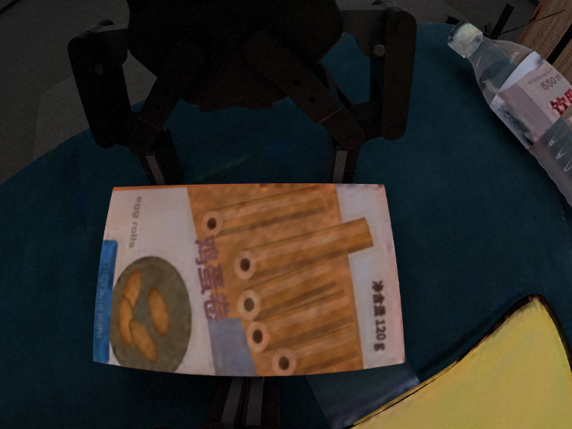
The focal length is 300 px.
the clear water bottle at x=536, y=86 depth from viewpoint	15.1 centimetres
the spot at x=467, y=394 distance from lens	12.7 centimetres
the spot at x=96, y=159 vs the spot at x=81, y=316 closest	the spot at x=81, y=316
sensor-to-spot at x=45, y=209 distance	17.4 centimetres
Distance (the clear water bottle at x=536, y=86, the spot at x=467, y=394)	21.6 centimetres
the spot at x=554, y=110 depth (from camera)	14.5 centimetres
